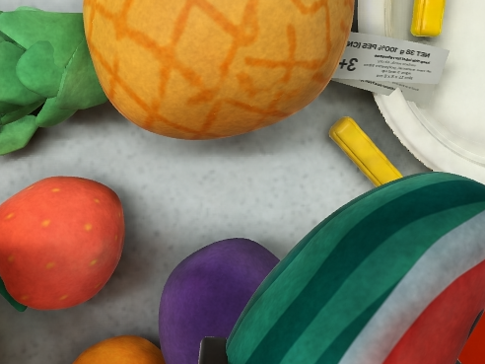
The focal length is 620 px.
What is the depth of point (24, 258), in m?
0.233
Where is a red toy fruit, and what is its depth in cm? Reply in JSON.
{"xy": [69, 223], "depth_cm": 23.6}
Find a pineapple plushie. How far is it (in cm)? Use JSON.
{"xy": [281, 32], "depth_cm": 19.5}
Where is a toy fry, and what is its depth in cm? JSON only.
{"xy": [429, 25], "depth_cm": 27.6}
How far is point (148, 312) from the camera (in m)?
0.297
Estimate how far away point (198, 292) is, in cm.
24.2
